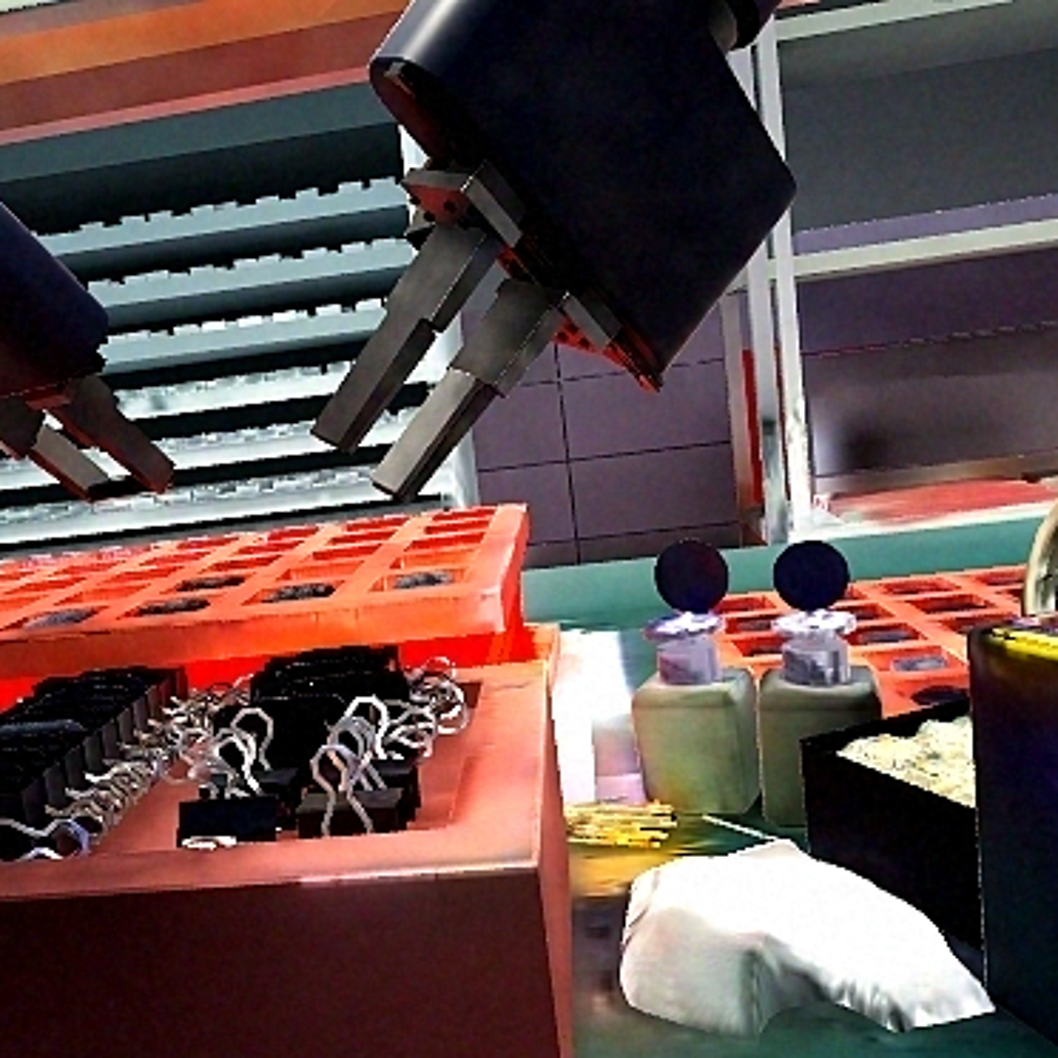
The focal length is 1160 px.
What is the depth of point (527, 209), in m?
0.367
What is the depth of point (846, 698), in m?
0.524
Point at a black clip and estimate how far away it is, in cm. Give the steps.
Position in the image: (203, 823)
Edges: (179, 804), (283, 804)
Span in the image = 283 − 179 = 104 px
Actual span ≈ 3.3 cm
Distance from the camera = focal length × actual span ÷ span in the image = 1160 × 3.3 ÷ 104 = 36.8 cm
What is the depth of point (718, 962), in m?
0.406
